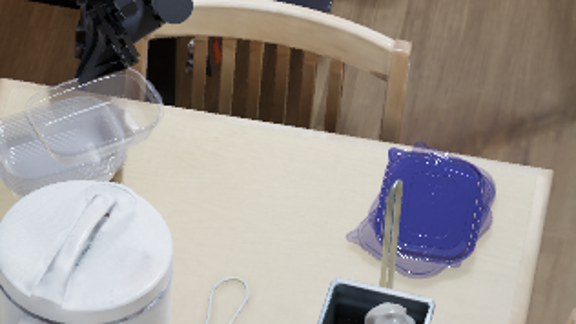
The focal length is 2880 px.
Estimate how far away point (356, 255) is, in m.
4.46
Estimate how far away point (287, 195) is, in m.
4.55
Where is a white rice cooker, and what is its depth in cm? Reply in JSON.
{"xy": [106, 315], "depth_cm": 409.7}
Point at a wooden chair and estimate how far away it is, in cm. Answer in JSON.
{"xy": [263, 24], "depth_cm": 471.0}
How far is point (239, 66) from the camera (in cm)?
585.4
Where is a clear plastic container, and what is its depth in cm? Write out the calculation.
Location: (108, 128)
Edges: (33, 136), (158, 94)
Size in pixels = √((158 − 33)² + (136 − 94)²) = 132 px
Physical size ≈ 21.0 cm
Depth = focal length × physical size ÷ size in pixels = 2880 × 21.0 ÷ 132 = 458.2 cm
